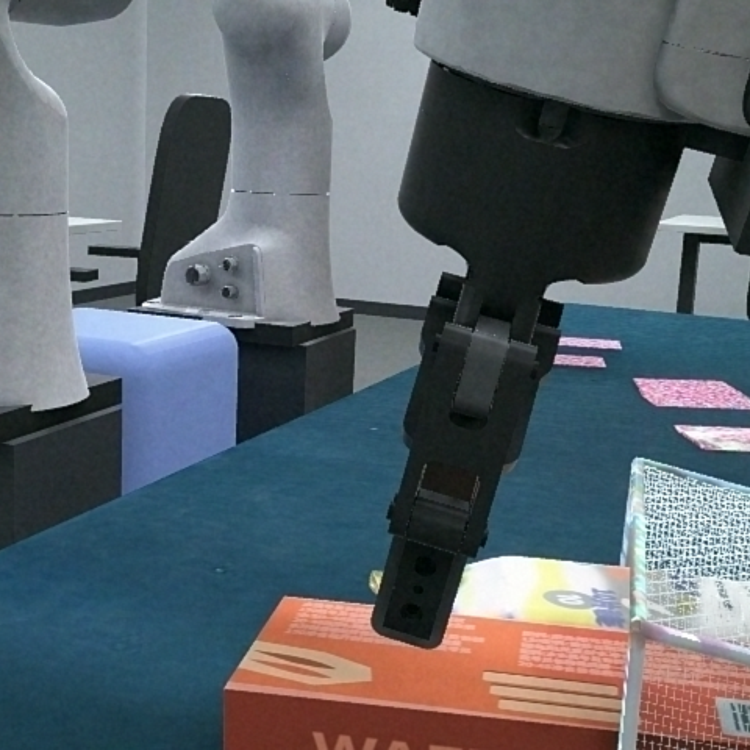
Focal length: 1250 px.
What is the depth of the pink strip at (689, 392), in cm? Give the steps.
Actual span ≈ 9.4 cm
Opposite edges: (640, 391), (746, 395)
Apparent span = sqrt((746 - 640)^2 + (395 - 391)^2) = 106 px
Depth = focal length * actual span / apparent span = 1250 * 9.4 / 106 = 110.8 cm
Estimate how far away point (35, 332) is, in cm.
90.4
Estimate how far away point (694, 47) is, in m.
0.305
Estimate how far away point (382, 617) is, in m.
0.368
